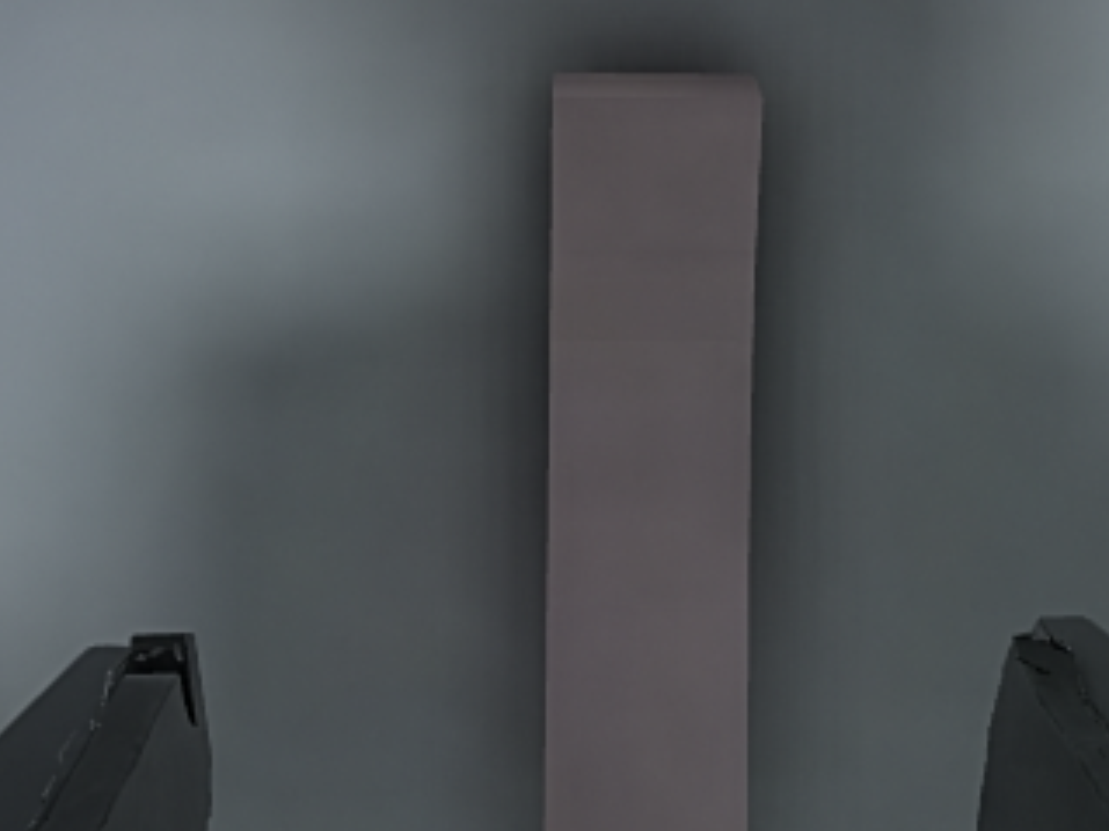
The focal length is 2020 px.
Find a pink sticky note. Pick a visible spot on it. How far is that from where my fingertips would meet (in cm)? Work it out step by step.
Where the fingertips would meet: pixel (593, 730), depth ≈ 10.0 cm
Pink sticky note: pixel (644, 220), depth ≈ 19.3 cm
Forward = object depth − fingertip depth = 19.3 − 10.0 = 9.3 cm
Right of the fingertips ≈ 0.7 cm
Down from the fingertips ≈ -3.2 cm
Total distance = √(forward² + right² + down²) = √(9.3² + 0.7² + (-3.2)²) = 9.9 cm
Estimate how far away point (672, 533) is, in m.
0.197
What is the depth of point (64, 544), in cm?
21.8
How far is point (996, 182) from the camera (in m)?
0.201
